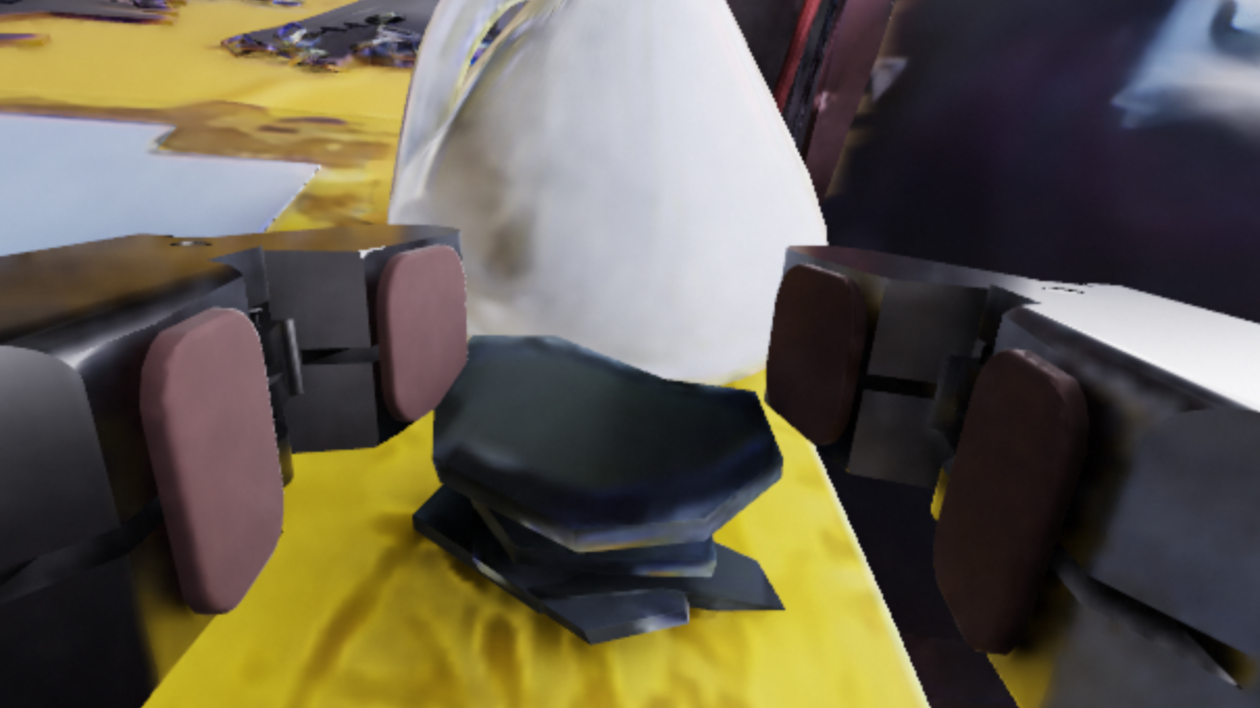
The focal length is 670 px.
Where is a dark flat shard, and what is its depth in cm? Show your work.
Position in the image: (563, 471)
Edge pixels: (435, 407), (758, 497)
Size in the image = √((758 - 435)² + (497 - 407)²) = 335 px
Physical size ≈ 6.5 cm
Distance = focal length · physical size / size in the image = 670 · 6.5 / 335 = 13.0 cm
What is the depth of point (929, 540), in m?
0.97
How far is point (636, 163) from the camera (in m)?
0.19
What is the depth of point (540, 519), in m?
0.12
